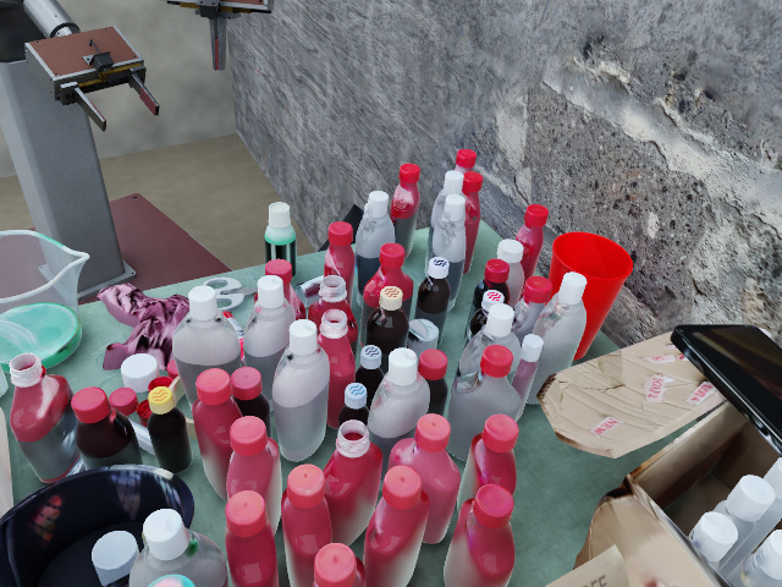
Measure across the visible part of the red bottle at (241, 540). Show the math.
Real size ≈ 3.8 cm
Edge pixels: (224, 542), (273, 537)
Size in the image = √((273 - 224)² + (542 - 537)²) = 49 px
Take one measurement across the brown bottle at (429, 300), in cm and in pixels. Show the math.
Real size ≈ 4.1 cm
Edge pixels: (416, 298), (448, 303)
Size in the image = √((448 - 416)² + (303 - 298)²) = 32 px
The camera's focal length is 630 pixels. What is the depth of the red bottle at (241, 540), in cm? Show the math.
Depth = focal length × real size / size in the image = 630 × 3.8 / 49 = 48.9 cm
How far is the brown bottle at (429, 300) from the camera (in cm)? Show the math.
Depth = focal length × real size / size in the image = 630 × 4.1 / 32 = 80.7 cm
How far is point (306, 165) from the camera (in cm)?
213.8
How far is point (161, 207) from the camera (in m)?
2.408
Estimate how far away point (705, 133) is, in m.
0.725
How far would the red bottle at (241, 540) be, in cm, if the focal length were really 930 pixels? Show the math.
Depth = focal length × real size / size in the image = 930 × 3.8 / 49 = 72.1 cm
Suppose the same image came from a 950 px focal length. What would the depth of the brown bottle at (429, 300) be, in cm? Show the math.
Depth = focal length × real size / size in the image = 950 × 4.1 / 32 = 121.7 cm
